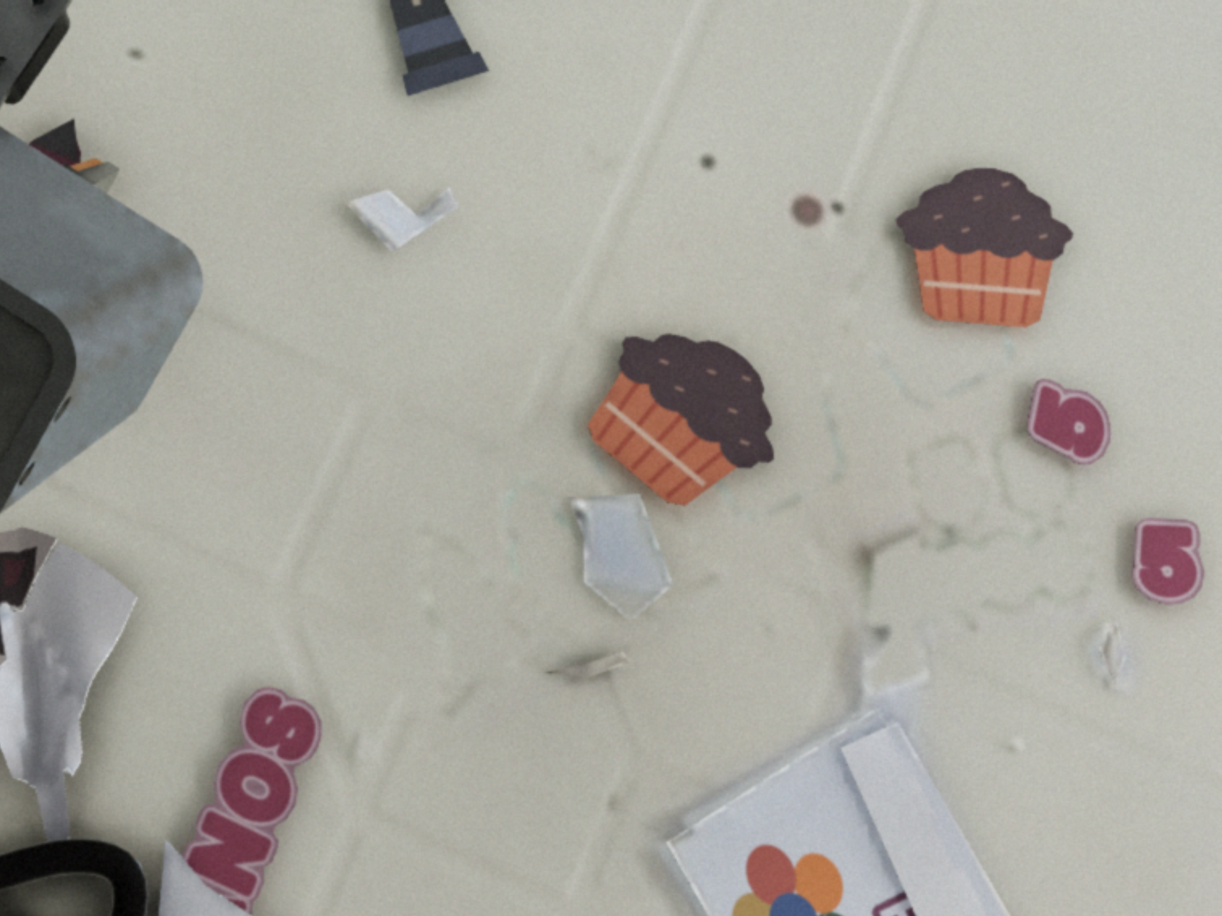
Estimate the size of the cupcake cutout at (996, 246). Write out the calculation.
Real size: about 4.7 cm
Edge pixels: (904, 239), (1063, 252)
Size in pixels = sqrt((1063 - 904)^2 + (252 - 239)^2) = 160 px
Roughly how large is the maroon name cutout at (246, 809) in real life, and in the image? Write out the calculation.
Real size: about 5.1 cm
Edge pixels: (213, 891), (292, 697)
Size in pixels = sqrt((292 - 213)^2 + (891 - 697)^2) = 209 px
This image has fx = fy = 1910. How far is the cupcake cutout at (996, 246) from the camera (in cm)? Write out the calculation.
Depth = focal length * real size / size in pixels = 1910 * 4.7 / 160 = 56.1 cm
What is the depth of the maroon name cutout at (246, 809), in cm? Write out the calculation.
Depth = focal length * real size / size in pixels = 1910 * 5.1 / 209 = 46.6 cm
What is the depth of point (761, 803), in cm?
49.1
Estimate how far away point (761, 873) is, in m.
0.486
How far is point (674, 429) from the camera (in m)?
0.514
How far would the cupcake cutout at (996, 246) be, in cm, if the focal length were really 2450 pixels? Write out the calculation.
Depth = focal length * real size / size in pixels = 2450 * 4.7 / 160 = 72.0 cm
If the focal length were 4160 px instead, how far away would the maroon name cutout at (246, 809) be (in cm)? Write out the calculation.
Depth = focal length * real size / size in pixels = 4160 * 5.1 / 209 = 101.5 cm
